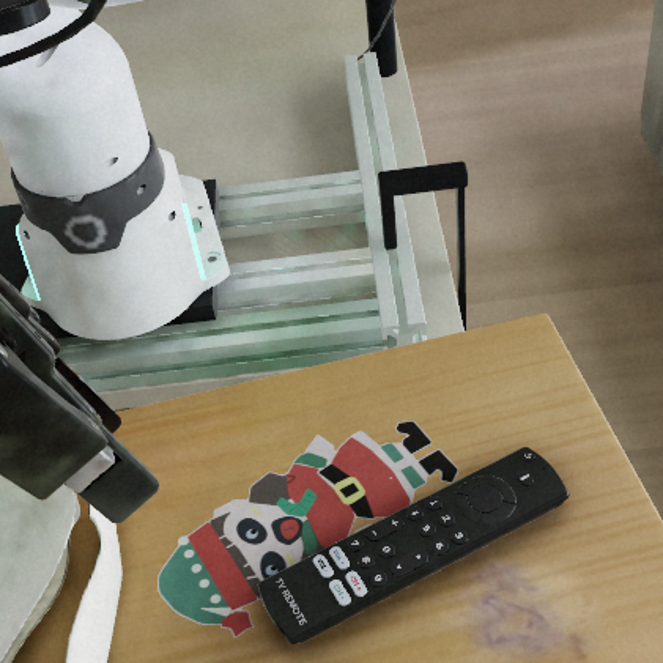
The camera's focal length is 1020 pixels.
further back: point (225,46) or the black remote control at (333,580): point (225,46)
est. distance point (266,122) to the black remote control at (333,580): 0.79 m
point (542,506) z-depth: 0.49 m
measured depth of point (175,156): 1.15 m
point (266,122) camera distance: 1.18 m
